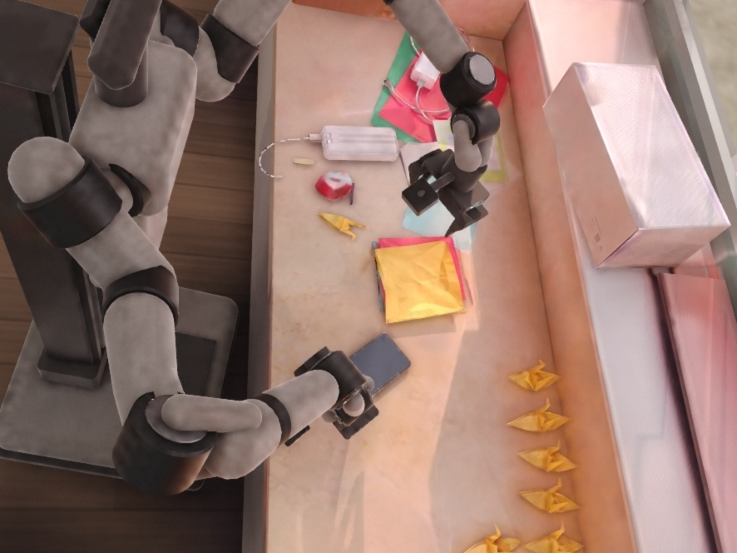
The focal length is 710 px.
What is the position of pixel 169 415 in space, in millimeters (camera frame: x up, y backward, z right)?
(-132, -670, -189)

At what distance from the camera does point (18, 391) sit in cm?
160.0

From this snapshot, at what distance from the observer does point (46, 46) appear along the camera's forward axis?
0.795m

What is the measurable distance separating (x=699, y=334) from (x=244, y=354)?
1.195 meters

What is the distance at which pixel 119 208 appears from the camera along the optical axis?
810mm

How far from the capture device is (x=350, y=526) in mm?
1108

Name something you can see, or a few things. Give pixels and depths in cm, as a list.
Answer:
- red paper sheet (404, 116): 150.7 cm
- yellow paper sheet (426, 276): 133.4 cm
- white box (626, 141): 120.9 cm
- yellow origami crane (536, 458): 122.6 cm
- white power bank (363, 141): 141.6 cm
- red origami sheet (415, 241): 136.8 cm

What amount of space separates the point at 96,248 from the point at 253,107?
5.430ft

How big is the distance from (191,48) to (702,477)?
0.989m

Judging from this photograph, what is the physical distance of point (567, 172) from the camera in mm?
1301

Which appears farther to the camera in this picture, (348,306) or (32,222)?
(348,306)

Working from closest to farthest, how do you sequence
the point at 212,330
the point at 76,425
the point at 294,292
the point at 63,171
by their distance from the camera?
1. the point at 63,171
2. the point at 294,292
3. the point at 76,425
4. the point at 212,330

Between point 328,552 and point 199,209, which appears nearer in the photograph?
point 328,552

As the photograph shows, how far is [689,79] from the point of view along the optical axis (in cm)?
145.9

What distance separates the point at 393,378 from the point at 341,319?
0.458ft

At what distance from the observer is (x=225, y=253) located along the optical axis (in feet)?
6.920

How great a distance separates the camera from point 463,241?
1.409 metres

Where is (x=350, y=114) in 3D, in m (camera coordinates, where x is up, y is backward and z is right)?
(0.334, -1.478, -0.037)
